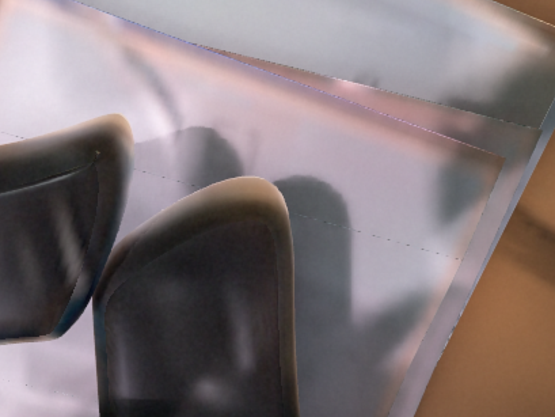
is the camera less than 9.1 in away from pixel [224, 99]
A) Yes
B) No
A
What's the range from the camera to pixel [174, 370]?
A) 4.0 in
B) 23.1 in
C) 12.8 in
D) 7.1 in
A
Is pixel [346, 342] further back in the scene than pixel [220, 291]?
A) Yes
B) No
A
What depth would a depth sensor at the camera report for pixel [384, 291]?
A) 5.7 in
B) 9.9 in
A
